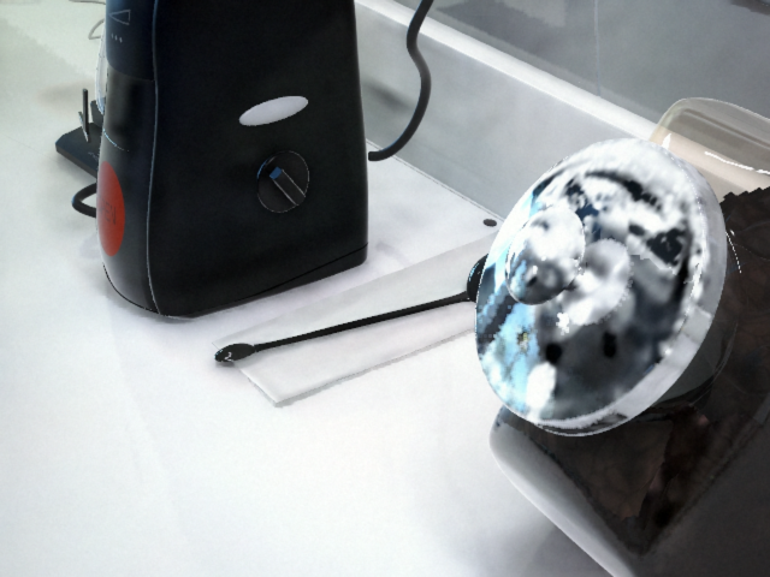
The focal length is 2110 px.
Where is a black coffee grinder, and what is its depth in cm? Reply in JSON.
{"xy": [242, 148], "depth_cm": 121.0}
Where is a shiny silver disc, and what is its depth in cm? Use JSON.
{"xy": [653, 255], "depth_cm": 86.8}
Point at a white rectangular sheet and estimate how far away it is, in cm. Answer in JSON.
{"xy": [278, 374], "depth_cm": 117.0}
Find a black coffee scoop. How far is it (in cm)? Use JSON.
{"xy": [472, 293], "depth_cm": 123.2}
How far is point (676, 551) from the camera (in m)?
0.891
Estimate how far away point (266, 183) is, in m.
1.222
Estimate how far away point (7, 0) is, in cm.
182.9
